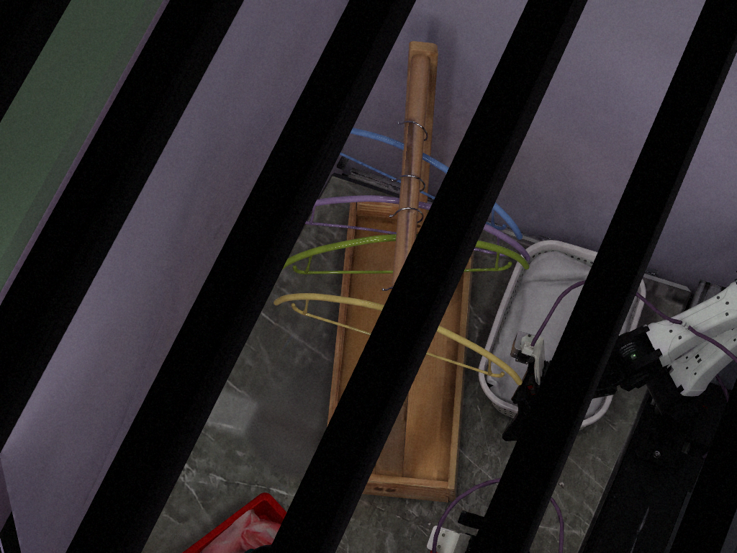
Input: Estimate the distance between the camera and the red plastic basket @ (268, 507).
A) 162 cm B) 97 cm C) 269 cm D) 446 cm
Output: D) 446 cm
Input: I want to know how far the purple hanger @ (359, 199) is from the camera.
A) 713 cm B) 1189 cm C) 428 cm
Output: C) 428 cm
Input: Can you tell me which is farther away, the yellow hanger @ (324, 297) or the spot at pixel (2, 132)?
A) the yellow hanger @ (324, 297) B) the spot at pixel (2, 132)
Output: A) the yellow hanger @ (324, 297)
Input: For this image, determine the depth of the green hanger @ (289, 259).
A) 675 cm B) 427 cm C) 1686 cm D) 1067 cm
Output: B) 427 cm
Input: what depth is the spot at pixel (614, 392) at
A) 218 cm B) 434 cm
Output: B) 434 cm
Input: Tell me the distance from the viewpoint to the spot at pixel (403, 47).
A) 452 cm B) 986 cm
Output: A) 452 cm
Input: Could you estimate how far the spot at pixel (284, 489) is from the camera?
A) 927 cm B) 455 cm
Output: B) 455 cm
